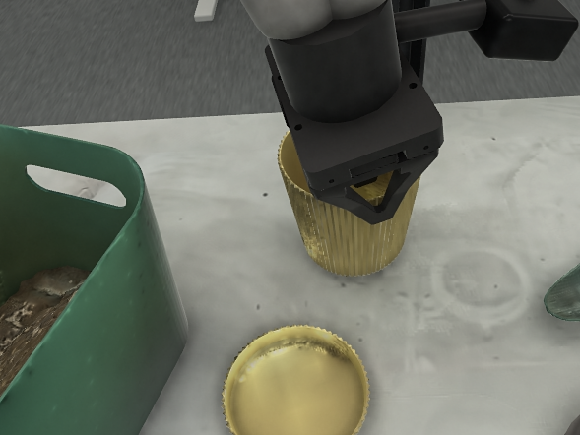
Query: For the gold pot saucer @ (310,374) and pixel (494,66), which is farther from the camera?
Result: Pixel (494,66).
Query: What's the z-distance of pixel (28,370) from the camera?
Result: 0.225 m.
Query: Along the viewing direction, how far away is pixel (62,425)?
Result: 0.260 m.
